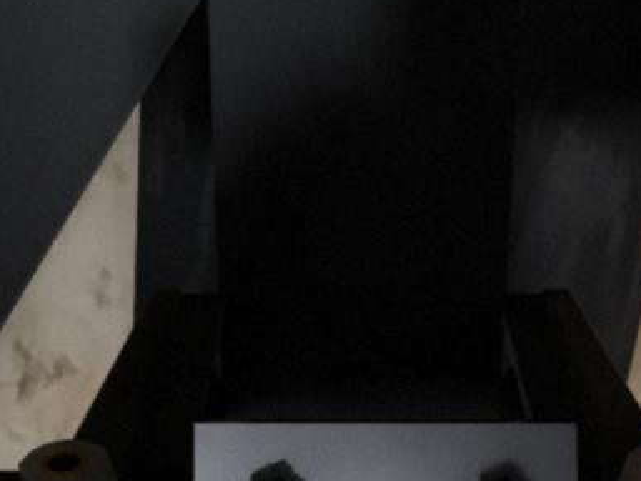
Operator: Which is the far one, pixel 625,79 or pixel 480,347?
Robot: Pixel 625,79.
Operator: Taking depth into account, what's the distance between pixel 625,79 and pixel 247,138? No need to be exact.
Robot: It's about 16 centimeters.
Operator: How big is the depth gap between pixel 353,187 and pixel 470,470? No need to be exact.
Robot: 11 centimeters, approximately.
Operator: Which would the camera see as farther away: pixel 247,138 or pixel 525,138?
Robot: Probably pixel 525,138.
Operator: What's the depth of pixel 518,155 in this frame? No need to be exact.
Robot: The camera is 34 centimeters from pixel 518,155.
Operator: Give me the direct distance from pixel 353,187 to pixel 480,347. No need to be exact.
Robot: approx 4 centimeters
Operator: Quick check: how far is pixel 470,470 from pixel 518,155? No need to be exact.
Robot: They're about 26 centimeters apart.
